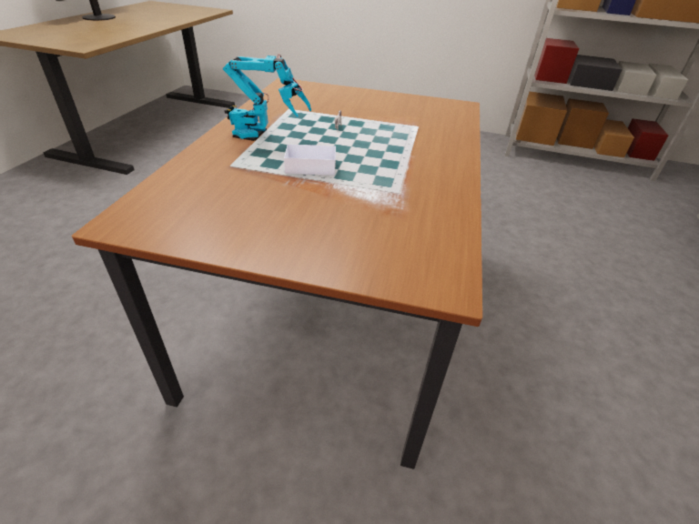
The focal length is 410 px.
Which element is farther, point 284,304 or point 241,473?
point 284,304

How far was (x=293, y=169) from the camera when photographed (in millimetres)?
1194

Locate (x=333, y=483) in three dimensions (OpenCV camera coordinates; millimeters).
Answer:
(-48, 673, 1251)

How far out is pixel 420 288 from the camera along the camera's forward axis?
0.855m

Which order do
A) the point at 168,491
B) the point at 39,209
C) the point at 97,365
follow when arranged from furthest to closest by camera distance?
the point at 39,209 → the point at 97,365 → the point at 168,491

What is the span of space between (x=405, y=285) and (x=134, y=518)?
1028 millimetres

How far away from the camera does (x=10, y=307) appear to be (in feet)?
5.679

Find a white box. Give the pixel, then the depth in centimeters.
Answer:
(305,161), 117.8 centimeters

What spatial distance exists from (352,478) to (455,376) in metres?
0.547

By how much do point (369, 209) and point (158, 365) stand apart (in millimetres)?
805

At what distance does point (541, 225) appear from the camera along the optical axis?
7.870ft

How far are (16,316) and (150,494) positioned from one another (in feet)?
3.395

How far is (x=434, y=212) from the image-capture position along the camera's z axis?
1.083 meters

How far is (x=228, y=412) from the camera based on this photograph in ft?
4.632

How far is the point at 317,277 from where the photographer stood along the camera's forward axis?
2.841 feet

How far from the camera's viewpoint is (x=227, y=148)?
4.320ft

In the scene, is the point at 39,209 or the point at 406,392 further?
the point at 39,209

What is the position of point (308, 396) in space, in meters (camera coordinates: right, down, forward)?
(-0.148, 0.481, 1.474)
